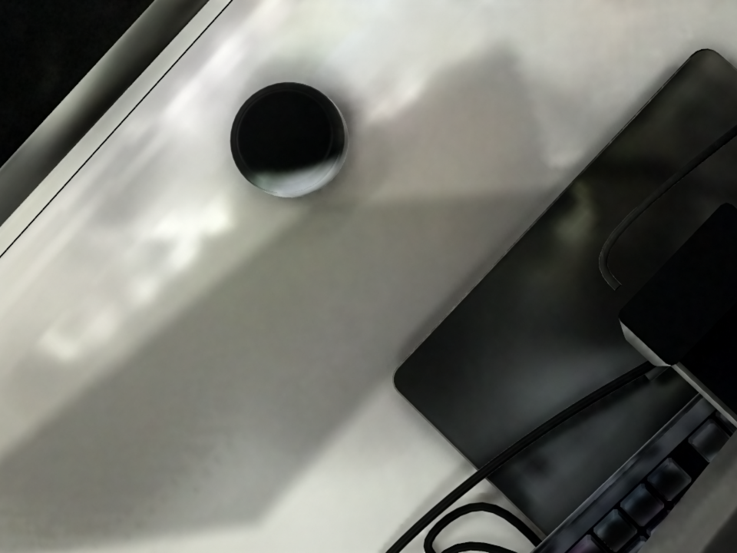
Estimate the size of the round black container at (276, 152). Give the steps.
Real span ~ 6.5 cm
Edge pixels: (247, 99), (330, 181)
Span in the image = sqrt((330 - 247)**2 + (181 - 99)**2) = 117 px
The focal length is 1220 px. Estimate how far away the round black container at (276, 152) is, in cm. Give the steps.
Depth = focal length * real span / span in the image = 1220 * 6.5 / 117 = 67.8 cm
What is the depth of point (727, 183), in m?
0.647
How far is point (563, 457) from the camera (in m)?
0.653
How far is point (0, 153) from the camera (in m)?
1.491
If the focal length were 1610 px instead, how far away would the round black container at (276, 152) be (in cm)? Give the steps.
Depth = focal length * real span / span in the image = 1610 * 6.5 / 117 = 89.4 cm
